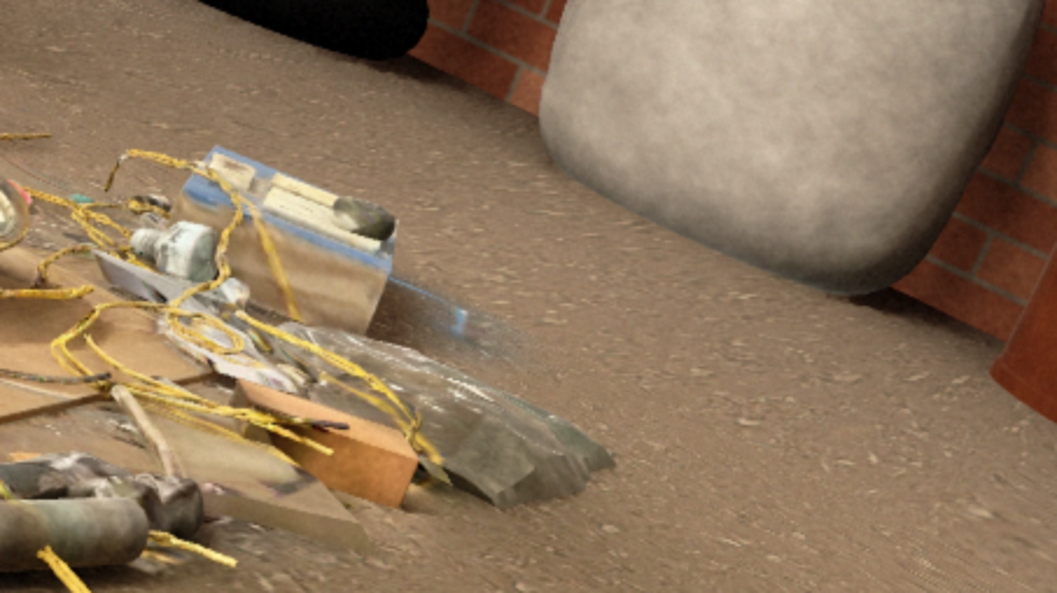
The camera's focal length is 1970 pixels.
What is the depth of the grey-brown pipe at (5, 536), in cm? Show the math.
Actual span ≈ 2.7 cm
Opposite edges: (4, 501), (7, 571)
Span in the image = √((7 − 4)² + (571 − 501)²) = 70 px
Distance = focal length × actual span / span in the image = 1970 × 2.7 / 70 = 76.0 cm
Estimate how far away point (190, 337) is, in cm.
115.1
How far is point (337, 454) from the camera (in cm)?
103.1
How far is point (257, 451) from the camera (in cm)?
100.4
